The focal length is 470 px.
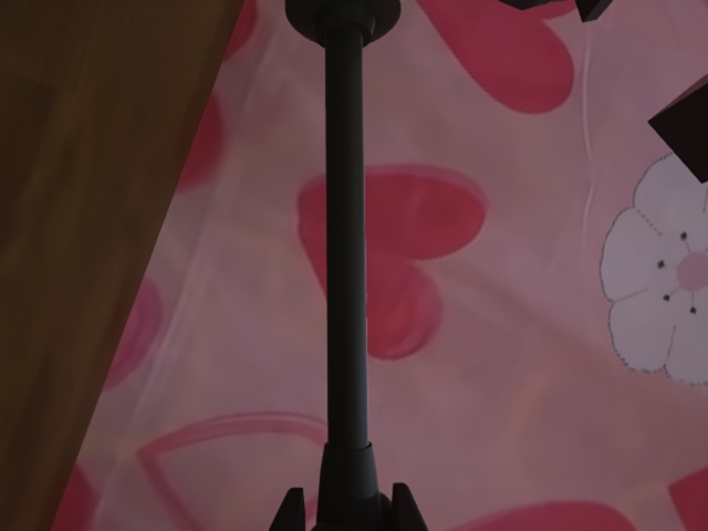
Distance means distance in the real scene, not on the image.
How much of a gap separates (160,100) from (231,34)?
103 millimetres

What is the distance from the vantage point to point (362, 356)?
107 millimetres

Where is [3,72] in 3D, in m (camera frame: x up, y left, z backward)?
(0.075, 0.136, -0.182)

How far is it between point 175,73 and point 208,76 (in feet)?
0.164

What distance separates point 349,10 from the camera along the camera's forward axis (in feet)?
0.365

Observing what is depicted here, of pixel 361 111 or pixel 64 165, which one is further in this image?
pixel 64 165

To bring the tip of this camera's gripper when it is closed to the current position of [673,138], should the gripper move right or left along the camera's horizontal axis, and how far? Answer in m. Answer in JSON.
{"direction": "right", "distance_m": 0.093}

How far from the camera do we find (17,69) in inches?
7.39

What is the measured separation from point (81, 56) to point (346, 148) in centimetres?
18.0

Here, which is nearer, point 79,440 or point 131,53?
point 131,53

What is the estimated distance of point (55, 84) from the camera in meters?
0.210

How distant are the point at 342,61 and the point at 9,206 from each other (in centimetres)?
17.9

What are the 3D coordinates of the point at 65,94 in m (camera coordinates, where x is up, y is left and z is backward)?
(0.079, 0.133, -0.218)

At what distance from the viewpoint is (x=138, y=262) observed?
0.344 m

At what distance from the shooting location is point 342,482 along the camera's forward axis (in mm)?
101

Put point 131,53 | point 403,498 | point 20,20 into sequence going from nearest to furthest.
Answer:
point 403,498 → point 20,20 → point 131,53

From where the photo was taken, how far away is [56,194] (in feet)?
0.771

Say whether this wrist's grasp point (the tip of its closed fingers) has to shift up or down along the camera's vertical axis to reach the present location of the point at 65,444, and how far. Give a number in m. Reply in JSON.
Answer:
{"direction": "down", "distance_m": 0.069}

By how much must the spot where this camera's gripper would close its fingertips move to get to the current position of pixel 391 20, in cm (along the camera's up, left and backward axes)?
(12.0, -1.1, -0.5)

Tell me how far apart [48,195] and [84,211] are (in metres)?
0.033

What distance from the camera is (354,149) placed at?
11.1cm

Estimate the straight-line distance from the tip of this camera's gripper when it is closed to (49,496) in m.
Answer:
0.325

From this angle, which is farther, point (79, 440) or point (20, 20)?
point (79, 440)

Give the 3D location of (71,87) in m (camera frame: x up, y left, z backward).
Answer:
(0.083, 0.132, -0.220)

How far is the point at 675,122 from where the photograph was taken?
0.430 feet

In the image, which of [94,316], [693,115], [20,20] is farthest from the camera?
[94,316]

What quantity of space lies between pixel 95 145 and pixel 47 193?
3.9 cm
